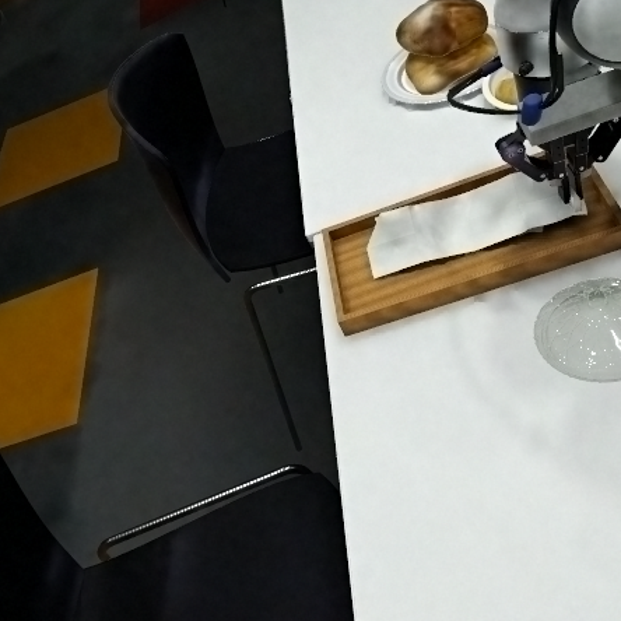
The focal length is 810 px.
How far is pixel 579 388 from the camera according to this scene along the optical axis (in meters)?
0.770

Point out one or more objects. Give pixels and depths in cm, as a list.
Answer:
- wooden tray wall (579,245): 84.7 cm
- white paper napkin (498,218): 90.3 cm

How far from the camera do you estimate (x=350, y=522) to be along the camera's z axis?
0.762 metres

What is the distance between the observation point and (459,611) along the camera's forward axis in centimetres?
67.8

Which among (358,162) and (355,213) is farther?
(358,162)

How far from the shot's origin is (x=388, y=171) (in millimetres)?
1075

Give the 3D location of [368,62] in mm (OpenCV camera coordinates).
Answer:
(93, -393, 1273)

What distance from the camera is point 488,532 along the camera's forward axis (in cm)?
71.2

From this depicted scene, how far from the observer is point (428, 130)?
3.611ft

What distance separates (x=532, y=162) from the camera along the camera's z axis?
85.5cm

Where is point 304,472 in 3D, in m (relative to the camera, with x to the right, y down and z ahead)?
(-0.010, 0.233, 1.207)

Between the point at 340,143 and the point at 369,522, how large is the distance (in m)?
0.587

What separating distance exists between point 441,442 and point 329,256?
0.281 m

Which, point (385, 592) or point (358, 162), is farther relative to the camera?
point (358, 162)

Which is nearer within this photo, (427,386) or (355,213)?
(427,386)

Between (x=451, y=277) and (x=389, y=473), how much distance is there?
237 mm

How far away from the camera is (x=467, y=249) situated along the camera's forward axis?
913mm

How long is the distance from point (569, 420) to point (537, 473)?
59 mm
